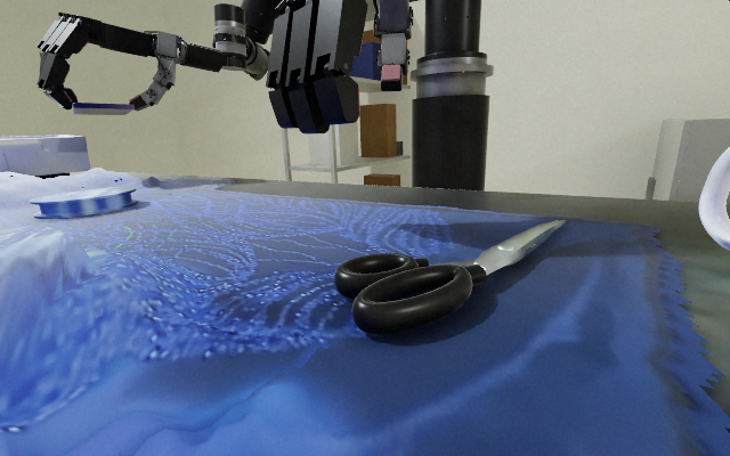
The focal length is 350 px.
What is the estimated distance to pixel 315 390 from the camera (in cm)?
12.6

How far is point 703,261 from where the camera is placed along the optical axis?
230mm

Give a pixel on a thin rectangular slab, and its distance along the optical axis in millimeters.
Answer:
(129, 107), 603 millimeters

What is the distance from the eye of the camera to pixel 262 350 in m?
0.149

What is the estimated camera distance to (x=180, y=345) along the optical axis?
151mm

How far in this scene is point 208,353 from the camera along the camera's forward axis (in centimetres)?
14.6

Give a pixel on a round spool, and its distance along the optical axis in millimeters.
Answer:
(118, 200), 450 millimeters

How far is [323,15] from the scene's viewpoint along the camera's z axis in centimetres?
24.3

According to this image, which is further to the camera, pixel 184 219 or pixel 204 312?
pixel 184 219

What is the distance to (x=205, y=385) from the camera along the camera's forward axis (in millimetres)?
130

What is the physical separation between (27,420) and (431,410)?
0.130 m

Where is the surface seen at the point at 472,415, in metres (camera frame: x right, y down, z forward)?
(0.035, 0.060, 0.113)

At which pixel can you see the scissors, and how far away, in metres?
[446,291], 0.165 metres

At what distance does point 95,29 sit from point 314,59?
0.582 m

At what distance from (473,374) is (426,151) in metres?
0.672

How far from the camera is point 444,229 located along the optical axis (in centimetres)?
31.4

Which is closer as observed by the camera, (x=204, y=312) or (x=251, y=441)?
(x=251, y=441)

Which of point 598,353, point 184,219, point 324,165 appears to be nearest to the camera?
point 598,353

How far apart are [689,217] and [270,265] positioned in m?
0.384

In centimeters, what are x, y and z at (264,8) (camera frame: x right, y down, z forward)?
(-28.5, -62.1, 99.5)
